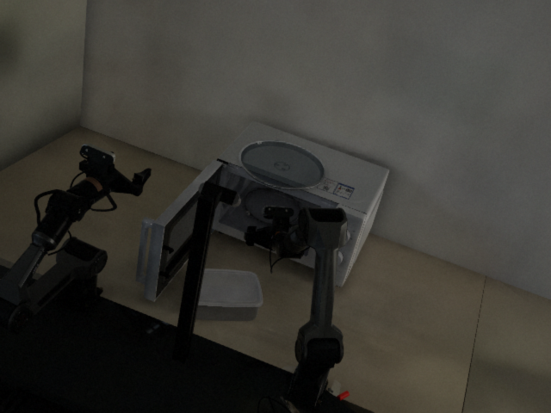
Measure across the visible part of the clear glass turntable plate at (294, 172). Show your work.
Actual size ≈ 24.2 cm
Edge pixels: (239, 154), (325, 176)
Size in pixels = √((325 - 239)² + (176 - 154)²) = 89 px
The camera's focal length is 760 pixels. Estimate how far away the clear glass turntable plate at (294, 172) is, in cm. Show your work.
Depth = focal length × actual size / size in pixels = 760 × 24.2 / 89 = 206.7 cm
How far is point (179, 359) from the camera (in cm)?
174.5
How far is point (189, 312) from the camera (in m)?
1.654
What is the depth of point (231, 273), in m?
1.979
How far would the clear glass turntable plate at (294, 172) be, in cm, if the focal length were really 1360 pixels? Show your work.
Depth = focal length × actual size / size in pixels = 1360 × 24.2 / 89 = 369.8 cm
